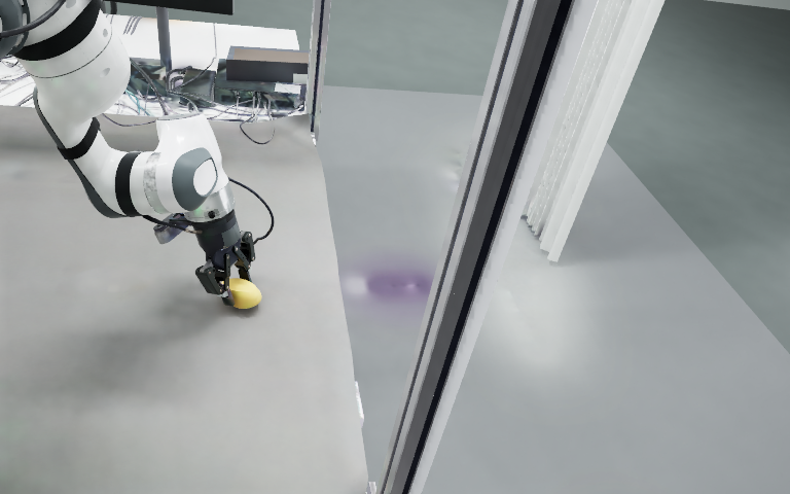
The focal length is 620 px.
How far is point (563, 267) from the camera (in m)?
2.638
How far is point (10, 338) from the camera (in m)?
1.023
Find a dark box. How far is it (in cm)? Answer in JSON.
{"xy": [245, 60], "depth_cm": 174.9}
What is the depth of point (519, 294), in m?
2.453
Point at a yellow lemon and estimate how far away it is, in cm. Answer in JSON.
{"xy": [246, 293], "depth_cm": 113.6}
